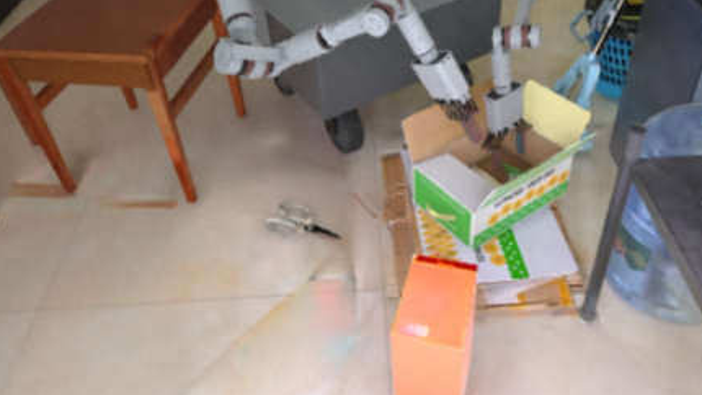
Is it the light blue mop seen at column 611, row 12 or the orange box seen at column 449, row 307 that's closer to the camera?
=> the orange box
Say whether the spot at column 38, row 28 is located less than 3 feet from the camera that shot this. (Y/N)
=> N
What is the distance between the camera and the chair seen at column 151, row 17, in feet?
=> 4.9 feet
Which of the two, the spot at column 431, row 338 or the spot at column 337, row 66, is further from the camera?
=> the spot at column 337, row 66
How far are the spot at column 38, row 28 and the light blue mop seen at column 611, row 12 from each other, in feet?
=> 4.6 feet
Say the depth of the spot at column 410, row 338. Report lengths in feet.
=> 3.1 feet
